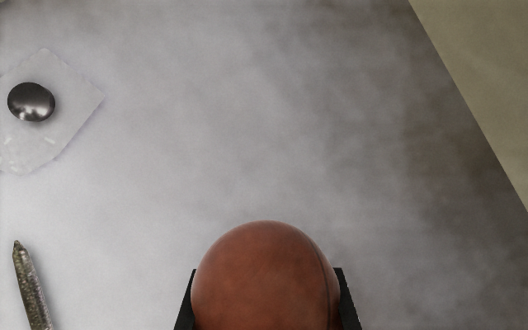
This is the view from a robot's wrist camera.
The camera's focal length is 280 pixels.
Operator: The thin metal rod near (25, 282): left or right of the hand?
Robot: left
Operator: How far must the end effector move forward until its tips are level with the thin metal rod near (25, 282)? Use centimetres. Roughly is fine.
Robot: 2
